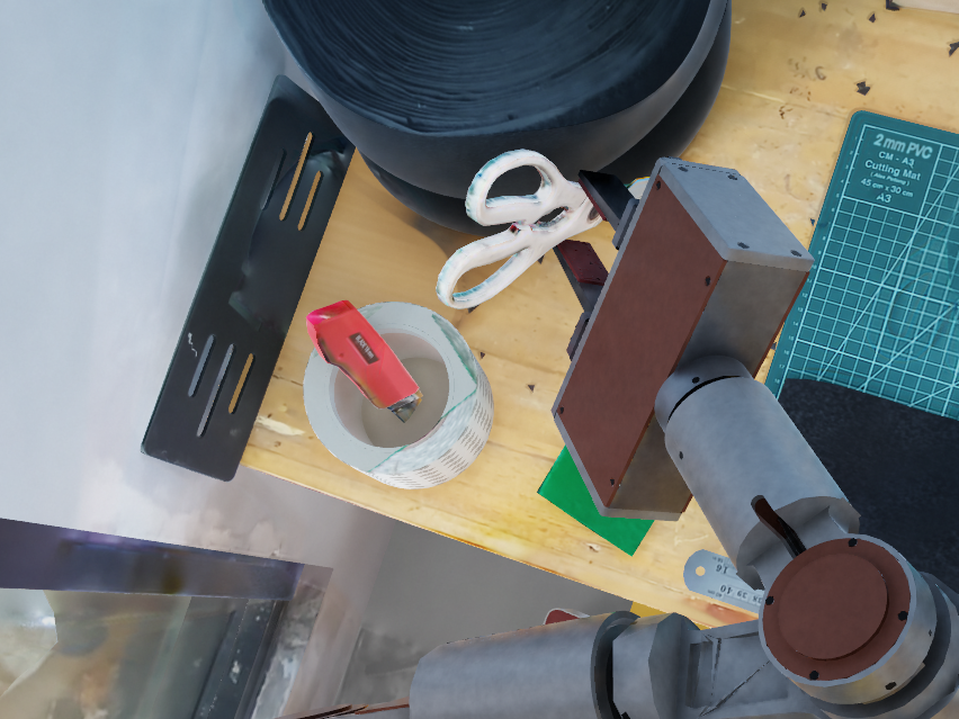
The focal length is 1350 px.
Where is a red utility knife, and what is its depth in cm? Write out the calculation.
Location: (330, 329)
Edges: (347, 377), (384, 341)
Size in the image = sqrt((384 - 347)^2 + (377 - 341)^2) = 52 px
Physical size ≈ 3.2 cm
Depth = focal length * physical size / size in the image = 1350 * 3.2 / 52 = 83.1 cm
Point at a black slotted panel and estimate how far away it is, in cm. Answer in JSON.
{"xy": [243, 253], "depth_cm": 90.8}
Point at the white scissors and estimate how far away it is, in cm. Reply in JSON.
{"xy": [539, 235], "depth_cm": 72.1}
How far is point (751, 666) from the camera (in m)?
0.568
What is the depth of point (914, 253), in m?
0.889
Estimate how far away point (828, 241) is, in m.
0.900
